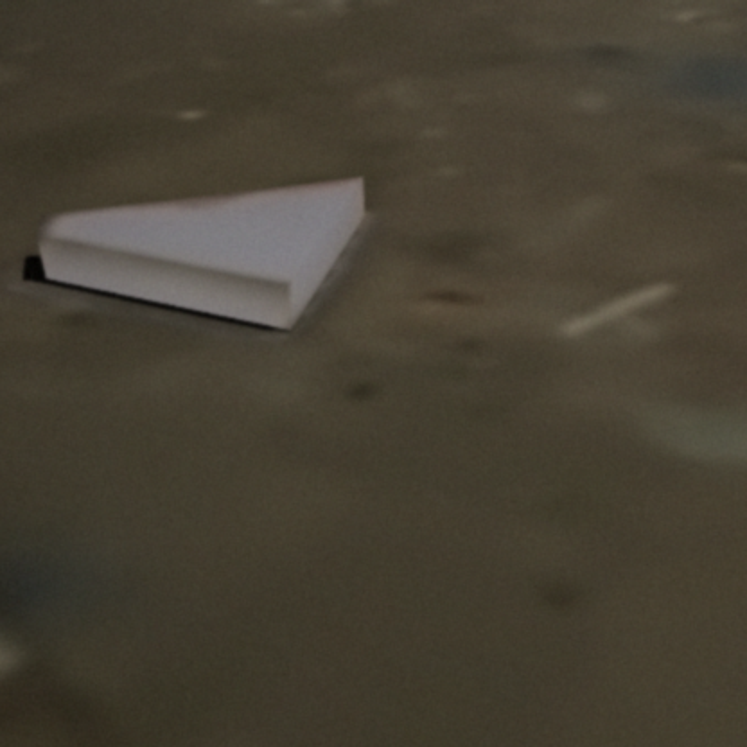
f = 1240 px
Can you estimate how long the small white triangular offcut is, in m?
I'd say 0.066 m.
From this vantage point, how far off is the small white triangular offcut, in m?
I'd say 0.287 m.
